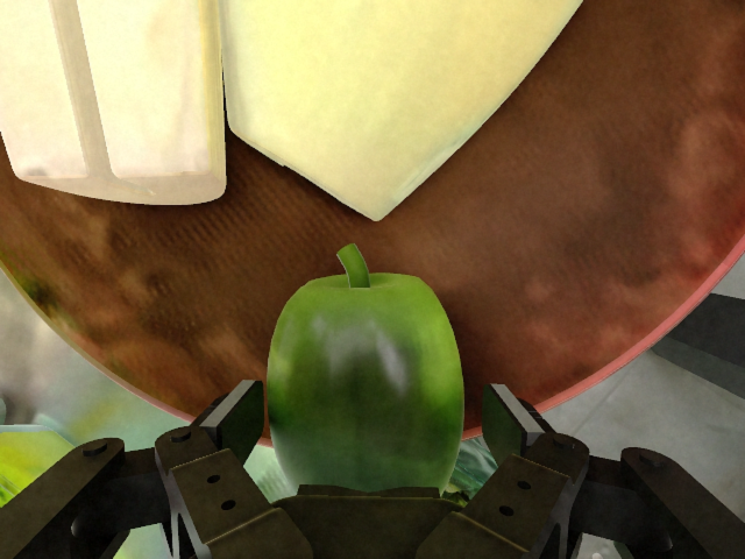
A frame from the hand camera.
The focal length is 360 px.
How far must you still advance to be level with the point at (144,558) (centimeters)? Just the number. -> 9.8
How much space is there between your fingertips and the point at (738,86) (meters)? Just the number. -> 0.212
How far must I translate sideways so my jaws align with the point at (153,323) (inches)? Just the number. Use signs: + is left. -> +5.2
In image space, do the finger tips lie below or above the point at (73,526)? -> above
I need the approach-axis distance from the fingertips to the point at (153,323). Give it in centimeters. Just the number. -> 6.8
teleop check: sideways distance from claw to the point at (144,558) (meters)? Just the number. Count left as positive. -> +0.170
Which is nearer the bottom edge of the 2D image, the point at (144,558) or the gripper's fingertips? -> the point at (144,558)
